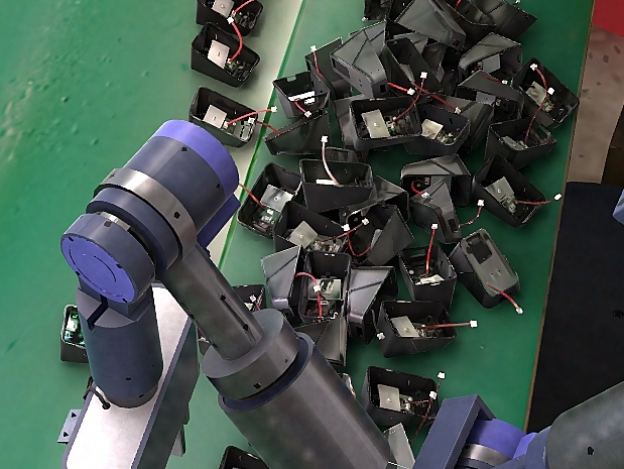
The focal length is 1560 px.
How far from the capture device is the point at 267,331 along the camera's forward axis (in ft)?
3.145

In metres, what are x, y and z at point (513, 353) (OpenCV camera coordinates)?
(0.176, 0.104, 1.363)

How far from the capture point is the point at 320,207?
4.632ft

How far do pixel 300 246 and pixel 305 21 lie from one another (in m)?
0.324

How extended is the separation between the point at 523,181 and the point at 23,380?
0.491 metres

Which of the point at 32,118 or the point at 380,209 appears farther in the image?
the point at 32,118

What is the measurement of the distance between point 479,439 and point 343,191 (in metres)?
0.353

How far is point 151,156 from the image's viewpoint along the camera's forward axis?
914 millimetres

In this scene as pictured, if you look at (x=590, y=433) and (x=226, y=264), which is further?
(x=226, y=264)

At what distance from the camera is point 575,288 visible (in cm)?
181.9

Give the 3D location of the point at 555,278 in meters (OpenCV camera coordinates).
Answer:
(0.286, 0.052, 1.828)

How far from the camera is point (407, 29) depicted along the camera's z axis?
1.559 meters

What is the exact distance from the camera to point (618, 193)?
6.247ft

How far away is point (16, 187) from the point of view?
4.886ft

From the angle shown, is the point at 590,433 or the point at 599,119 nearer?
the point at 590,433

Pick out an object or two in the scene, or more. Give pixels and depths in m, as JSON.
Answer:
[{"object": "black housing", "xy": [220, 54], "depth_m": 1.568}, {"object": "dark housing", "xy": [359, 311], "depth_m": 1.343}]

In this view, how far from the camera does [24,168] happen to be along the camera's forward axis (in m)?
1.503

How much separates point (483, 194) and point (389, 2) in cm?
27.8
